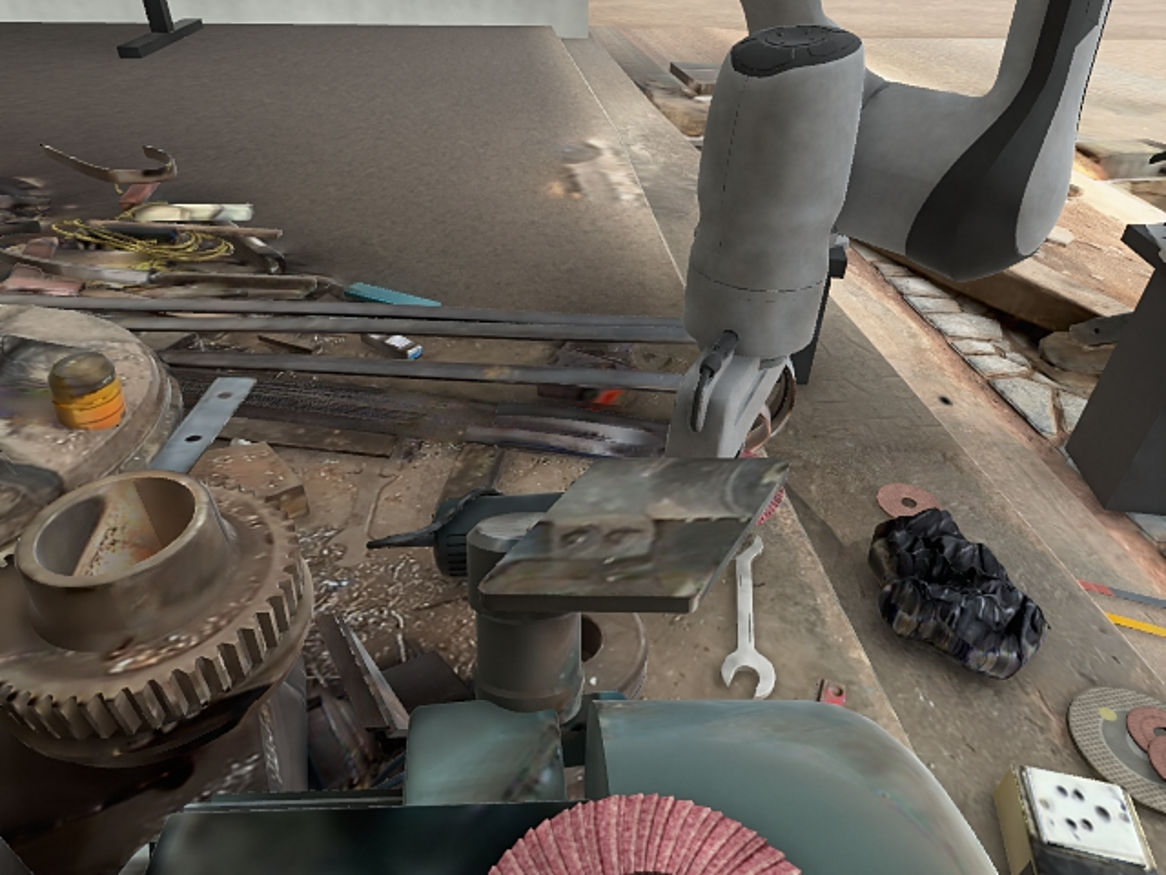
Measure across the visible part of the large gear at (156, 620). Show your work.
Physical size ≈ 14.9 cm
Edge pixels: (156, 468), (156, 761)
Apparent size = 761 - 468 = 293 px
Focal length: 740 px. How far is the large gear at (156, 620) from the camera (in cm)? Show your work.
Depth = focal length * physical size / apparent size = 740 * 14.9 / 293 = 37.6 cm
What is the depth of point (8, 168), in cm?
145.9
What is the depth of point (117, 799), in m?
0.375
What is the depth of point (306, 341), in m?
0.901
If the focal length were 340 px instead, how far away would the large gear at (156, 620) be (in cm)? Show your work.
Depth = focal length * physical size / apparent size = 340 * 14.9 / 293 = 17.3 cm
